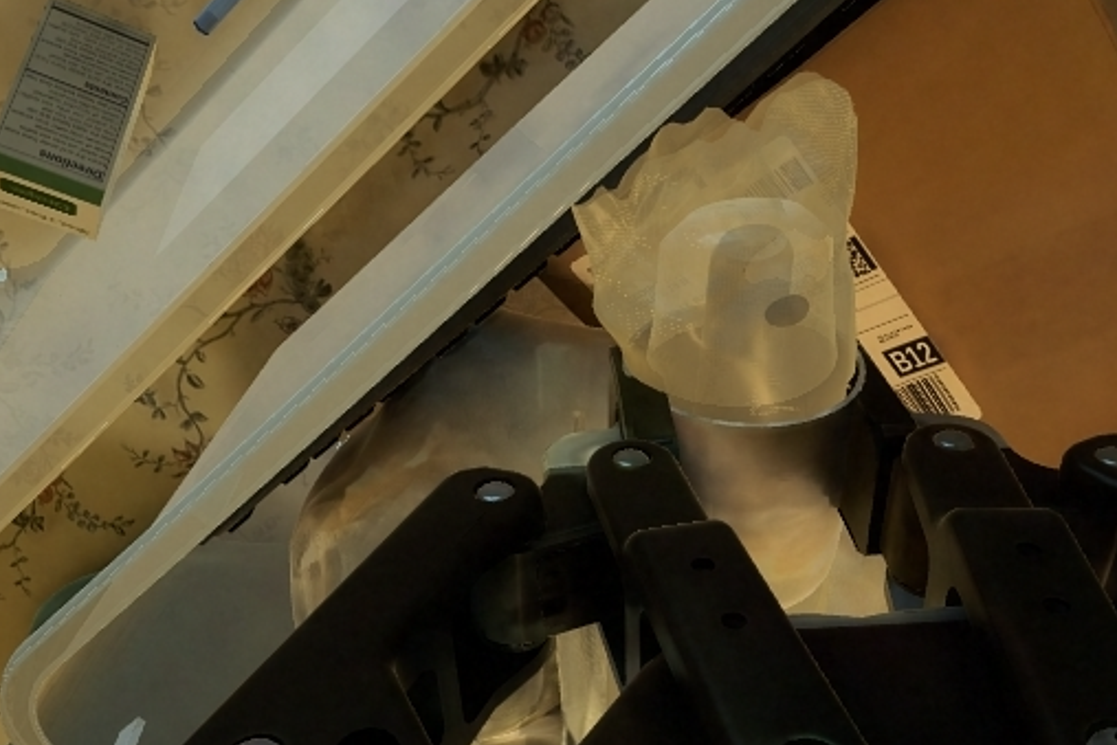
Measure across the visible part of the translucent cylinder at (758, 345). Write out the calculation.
Physical size ≈ 3.6 cm
Opposite edges: (622, 350), (857, 342)
Size in the image = √((857 − 622)² + (350 − 342)²) = 235 px
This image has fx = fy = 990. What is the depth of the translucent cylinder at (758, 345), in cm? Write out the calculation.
Depth = focal length × physical size / size in the image = 990 × 3.6 / 235 = 15.2 cm
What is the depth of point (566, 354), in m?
0.376
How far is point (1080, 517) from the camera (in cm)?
12.2
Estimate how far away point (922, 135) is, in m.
0.339
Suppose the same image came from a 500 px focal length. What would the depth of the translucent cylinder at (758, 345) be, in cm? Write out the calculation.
Depth = focal length × physical size / size in the image = 500 × 3.6 / 235 = 7.7 cm
